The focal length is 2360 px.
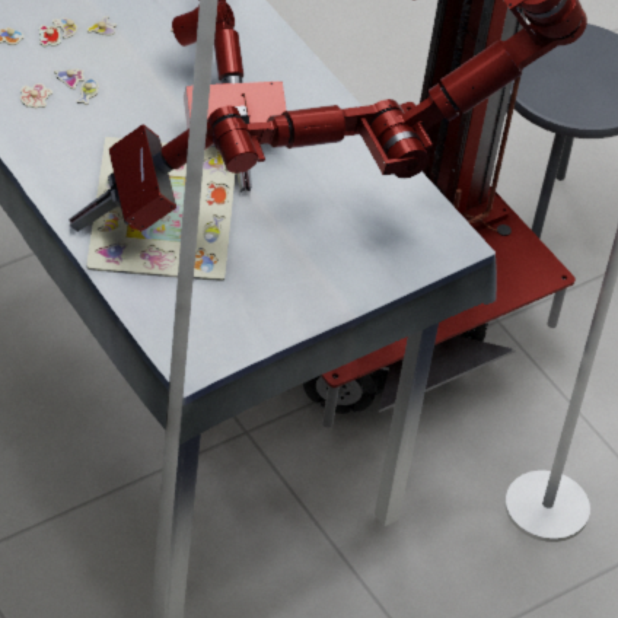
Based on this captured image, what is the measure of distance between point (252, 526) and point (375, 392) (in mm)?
359

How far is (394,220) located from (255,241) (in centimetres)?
23.7

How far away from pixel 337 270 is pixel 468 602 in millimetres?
812

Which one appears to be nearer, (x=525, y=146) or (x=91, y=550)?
(x=91, y=550)

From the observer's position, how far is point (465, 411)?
15.092 ft

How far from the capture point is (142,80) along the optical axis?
4057 mm

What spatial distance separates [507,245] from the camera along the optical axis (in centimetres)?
455.1

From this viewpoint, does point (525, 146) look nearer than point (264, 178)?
No

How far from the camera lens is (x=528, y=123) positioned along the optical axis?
517.4cm

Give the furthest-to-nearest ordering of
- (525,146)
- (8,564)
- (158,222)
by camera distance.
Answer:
1. (525,146)
2. (8,564)
3. (158,222)

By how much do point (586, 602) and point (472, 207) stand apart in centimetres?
80.3

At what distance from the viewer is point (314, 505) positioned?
14.474 ft

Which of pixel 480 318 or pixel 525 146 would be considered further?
pixel 525 146

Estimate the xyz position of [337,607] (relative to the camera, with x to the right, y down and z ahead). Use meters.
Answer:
(0.051, 0.536, 4.262)

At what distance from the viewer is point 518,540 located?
173.31 inches

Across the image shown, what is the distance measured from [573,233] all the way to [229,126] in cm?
147.3

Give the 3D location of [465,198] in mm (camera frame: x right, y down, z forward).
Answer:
(298, -209, 4495)

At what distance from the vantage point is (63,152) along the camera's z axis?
3922 mm

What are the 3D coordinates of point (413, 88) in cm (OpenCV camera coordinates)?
(23.0, -48.8, 521.5)

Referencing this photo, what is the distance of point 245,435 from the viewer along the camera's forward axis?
4509 millimetres

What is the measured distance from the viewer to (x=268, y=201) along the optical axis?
3.89 metres

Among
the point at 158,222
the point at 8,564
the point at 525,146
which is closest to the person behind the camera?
the point at 158,222

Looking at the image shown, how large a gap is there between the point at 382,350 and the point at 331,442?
0.27 m
